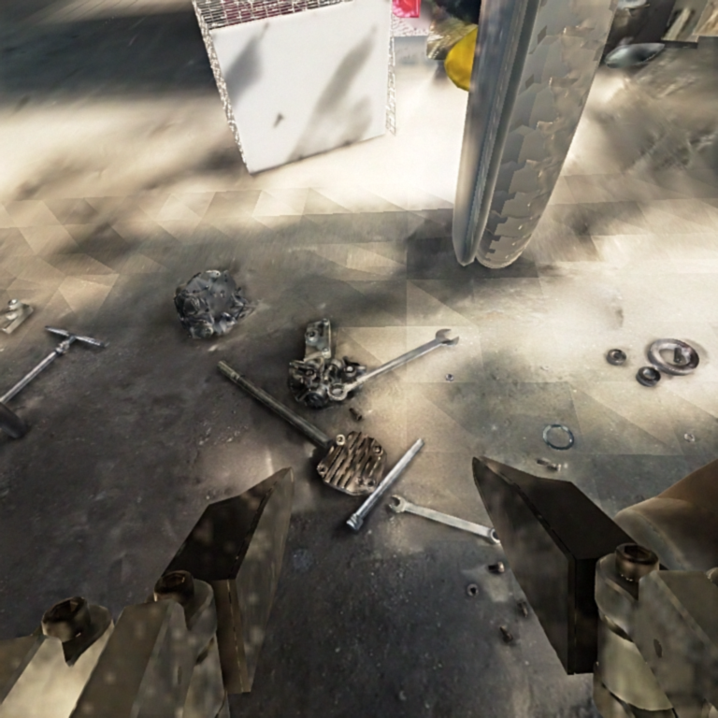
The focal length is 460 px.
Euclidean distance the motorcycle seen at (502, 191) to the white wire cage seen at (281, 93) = 81.3 cm
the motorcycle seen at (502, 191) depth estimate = 49.4 cm
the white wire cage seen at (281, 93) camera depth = 108.2 cm
